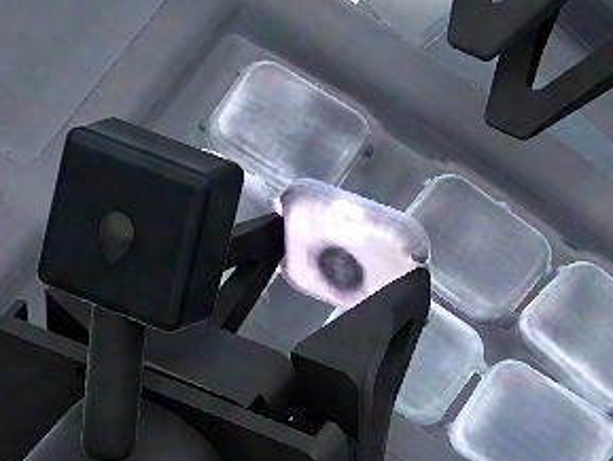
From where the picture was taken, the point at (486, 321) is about 144 cm away.
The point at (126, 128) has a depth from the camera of 116 cm.
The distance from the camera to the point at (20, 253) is 141 cm.
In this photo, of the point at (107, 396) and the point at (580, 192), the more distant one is the point at (580, 192).
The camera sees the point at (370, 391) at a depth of 121 cm.
